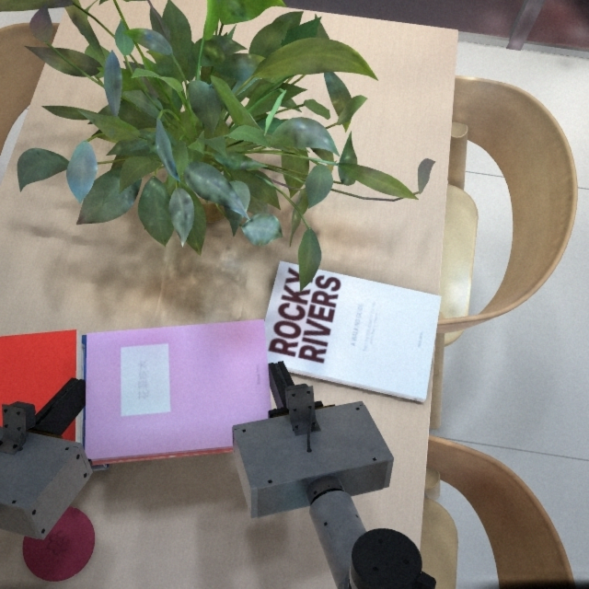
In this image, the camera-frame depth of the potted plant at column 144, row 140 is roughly 78 cm.
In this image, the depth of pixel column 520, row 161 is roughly 119 cm.
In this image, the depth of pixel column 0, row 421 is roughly 79 cm.
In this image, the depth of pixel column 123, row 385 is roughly 74 cm.
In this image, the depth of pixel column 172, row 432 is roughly 72 cm.
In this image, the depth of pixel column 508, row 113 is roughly 118 cm.
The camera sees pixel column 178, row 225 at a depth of 73 cm.
